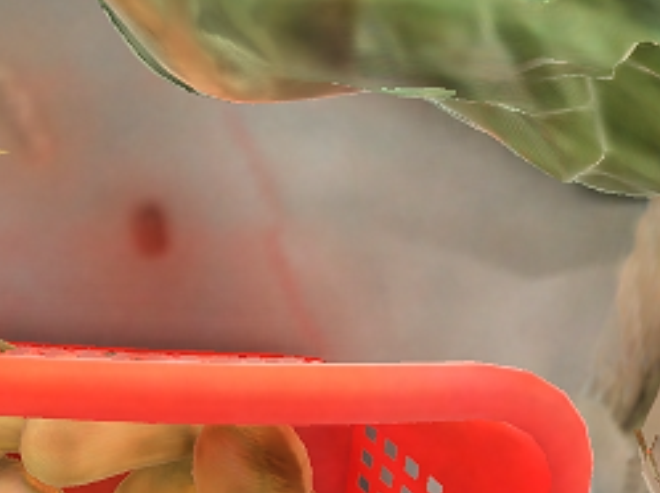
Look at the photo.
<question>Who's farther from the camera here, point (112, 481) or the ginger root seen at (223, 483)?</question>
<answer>point (112, 481)</answer>
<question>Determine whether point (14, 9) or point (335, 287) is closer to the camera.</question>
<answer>point (14, 9)</answer>
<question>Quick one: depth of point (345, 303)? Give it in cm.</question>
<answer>23.6</answer>
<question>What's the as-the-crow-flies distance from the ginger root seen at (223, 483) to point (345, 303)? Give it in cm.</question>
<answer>7.8</answer>
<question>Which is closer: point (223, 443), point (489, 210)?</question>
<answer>point (223, 443)</answer>
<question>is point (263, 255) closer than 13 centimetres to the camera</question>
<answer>no</answer>
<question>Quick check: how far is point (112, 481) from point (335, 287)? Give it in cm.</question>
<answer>10.2</answer>
